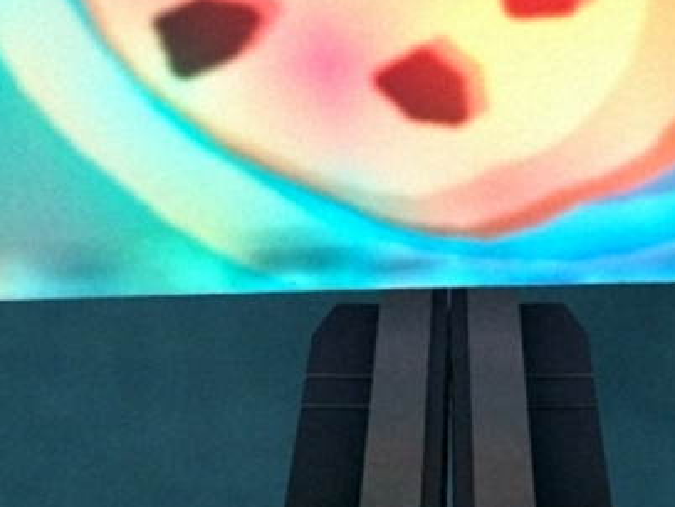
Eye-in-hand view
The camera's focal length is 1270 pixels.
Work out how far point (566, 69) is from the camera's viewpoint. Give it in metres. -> Roughly 0.108 metres
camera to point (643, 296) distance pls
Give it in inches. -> Roughly 10.1 inches
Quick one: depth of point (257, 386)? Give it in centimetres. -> Roughly 27.1 centimetres
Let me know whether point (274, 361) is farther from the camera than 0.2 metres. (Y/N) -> Y
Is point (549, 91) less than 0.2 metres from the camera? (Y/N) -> Y
